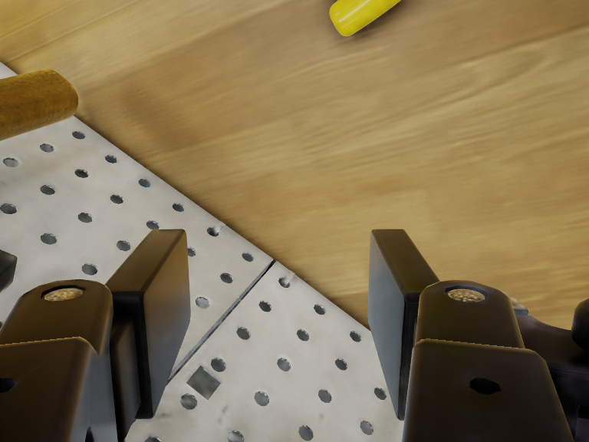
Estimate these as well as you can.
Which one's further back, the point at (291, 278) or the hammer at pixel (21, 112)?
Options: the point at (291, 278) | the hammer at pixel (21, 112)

the point at (291, 278)

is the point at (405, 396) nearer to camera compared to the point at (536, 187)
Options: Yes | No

Yes

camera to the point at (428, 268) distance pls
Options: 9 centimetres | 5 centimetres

9 centimetres

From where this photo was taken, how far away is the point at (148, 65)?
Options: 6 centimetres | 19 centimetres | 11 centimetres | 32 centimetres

32 centimetres

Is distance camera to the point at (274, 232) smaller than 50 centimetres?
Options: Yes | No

Yes

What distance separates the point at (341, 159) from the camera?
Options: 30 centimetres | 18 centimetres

30 centimetres

